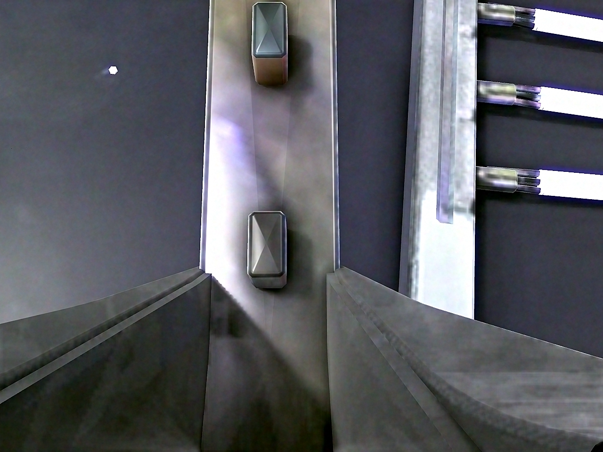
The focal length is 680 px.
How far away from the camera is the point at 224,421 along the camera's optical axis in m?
0.081

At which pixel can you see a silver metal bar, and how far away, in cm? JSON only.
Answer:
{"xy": [426, 273], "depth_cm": 16.7}

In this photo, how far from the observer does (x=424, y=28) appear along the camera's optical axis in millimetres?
194

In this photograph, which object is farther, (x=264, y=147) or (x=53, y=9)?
(x=53, y=9)

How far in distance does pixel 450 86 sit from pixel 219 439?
0.444 feet

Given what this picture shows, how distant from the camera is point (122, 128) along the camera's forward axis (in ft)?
0.644

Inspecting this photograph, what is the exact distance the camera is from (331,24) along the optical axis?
95 mm

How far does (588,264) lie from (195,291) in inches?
5.65

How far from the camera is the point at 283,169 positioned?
0.089 m

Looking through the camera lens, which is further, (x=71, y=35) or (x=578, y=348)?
(x=71, y=35)

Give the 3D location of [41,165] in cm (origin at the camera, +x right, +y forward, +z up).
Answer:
(-7.3, 19.1, 1.7)

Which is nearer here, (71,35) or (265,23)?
(265,23)

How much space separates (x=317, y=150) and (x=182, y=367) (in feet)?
0.117

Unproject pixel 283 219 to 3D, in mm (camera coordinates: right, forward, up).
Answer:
(-2, 80, 1)

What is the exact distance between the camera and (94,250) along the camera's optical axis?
0.183 meters

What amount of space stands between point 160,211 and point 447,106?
8.4 centimetres

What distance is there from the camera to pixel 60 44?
8.12 inches

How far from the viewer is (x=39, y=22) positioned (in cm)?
20.9
